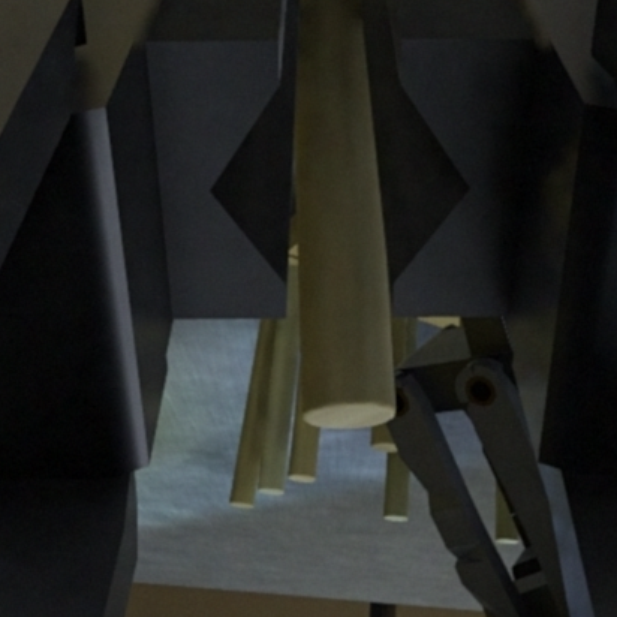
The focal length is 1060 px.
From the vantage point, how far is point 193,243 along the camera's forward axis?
0.067 m

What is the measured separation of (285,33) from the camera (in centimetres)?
10.3

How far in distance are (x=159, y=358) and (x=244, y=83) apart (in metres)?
0.017

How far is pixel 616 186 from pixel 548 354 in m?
0.011

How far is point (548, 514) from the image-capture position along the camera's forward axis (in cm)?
19.3

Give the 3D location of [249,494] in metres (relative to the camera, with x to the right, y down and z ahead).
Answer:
(-0.022, 0.069, 0.398)

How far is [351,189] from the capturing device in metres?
0.109

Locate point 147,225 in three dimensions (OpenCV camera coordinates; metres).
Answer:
(-0.009, -0.005, 0.060)

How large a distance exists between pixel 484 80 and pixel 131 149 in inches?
0.82

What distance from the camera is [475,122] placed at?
0.062 meters

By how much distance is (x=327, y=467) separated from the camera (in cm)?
76.2

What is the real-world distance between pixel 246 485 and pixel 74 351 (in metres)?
0.349

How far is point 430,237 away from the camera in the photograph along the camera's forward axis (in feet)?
0.217

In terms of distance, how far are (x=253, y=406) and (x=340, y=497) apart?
1.503 ft

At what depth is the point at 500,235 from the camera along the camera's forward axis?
0.066 metres

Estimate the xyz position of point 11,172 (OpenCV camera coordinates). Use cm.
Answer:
(-1.0, -0.5, 3.7)

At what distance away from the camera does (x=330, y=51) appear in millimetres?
115
